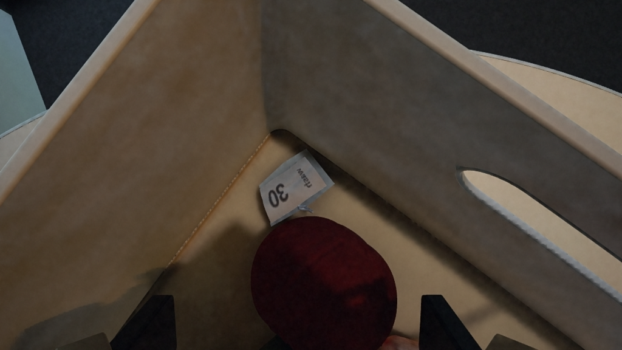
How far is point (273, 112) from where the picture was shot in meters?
0.203

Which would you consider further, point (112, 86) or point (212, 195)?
point (212, 195)

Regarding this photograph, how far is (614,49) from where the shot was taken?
4.453 feet

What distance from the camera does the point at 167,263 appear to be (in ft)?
0.737

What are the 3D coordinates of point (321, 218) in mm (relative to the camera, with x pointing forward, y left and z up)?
(189, -6, -23)

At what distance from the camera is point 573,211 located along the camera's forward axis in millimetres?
103

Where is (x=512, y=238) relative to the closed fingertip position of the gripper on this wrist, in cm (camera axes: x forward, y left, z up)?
(1.4, -9.1, 2.2)

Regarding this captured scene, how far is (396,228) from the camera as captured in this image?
232 millimetres

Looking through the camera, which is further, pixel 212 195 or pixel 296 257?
pixel 212 195

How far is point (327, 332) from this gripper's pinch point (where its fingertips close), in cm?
2.6

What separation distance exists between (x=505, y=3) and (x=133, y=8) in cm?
162.4

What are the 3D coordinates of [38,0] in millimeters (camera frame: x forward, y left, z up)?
(1383, 1038, 665)

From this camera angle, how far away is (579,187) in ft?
0.297

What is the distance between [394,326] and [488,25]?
1.451 m

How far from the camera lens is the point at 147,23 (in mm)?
82

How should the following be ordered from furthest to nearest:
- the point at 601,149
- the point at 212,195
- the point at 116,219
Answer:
the point at 212,195, the point at 116,219, the point at 601,149

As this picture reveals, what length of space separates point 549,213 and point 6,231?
272mm

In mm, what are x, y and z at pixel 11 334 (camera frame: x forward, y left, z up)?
(118, 97, -52)

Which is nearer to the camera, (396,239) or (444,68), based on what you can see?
(444,68)

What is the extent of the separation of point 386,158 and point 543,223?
0.141 meters

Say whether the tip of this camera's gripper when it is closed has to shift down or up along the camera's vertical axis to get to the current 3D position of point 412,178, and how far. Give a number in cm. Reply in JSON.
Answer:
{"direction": "up", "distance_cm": 4.8}

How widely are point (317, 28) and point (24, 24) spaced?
1.757 meters

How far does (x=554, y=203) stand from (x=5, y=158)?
307 mm

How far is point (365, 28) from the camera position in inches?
3.50

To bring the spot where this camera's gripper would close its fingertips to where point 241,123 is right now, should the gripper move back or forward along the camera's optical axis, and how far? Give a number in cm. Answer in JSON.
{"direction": "forward", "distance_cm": 3.8}

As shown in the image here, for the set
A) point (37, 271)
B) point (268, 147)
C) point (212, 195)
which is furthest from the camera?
point (268, 147)

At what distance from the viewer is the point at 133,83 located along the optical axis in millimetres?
91
